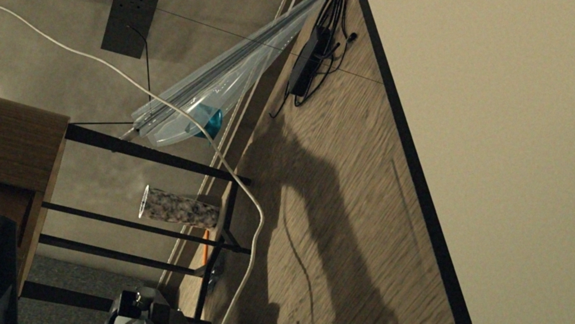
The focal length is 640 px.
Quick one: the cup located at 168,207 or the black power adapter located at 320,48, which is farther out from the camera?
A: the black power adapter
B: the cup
B

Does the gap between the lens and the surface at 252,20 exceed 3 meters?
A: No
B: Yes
A

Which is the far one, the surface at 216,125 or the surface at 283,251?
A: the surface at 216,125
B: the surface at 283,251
A

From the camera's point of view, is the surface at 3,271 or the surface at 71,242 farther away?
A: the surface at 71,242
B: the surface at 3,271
A

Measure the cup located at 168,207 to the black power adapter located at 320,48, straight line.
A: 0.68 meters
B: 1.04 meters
A

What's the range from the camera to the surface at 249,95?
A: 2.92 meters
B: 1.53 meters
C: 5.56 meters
B

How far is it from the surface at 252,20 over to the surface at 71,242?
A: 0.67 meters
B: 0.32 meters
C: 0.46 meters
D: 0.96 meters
A

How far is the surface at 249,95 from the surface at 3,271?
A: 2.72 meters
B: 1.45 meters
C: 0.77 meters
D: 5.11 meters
C

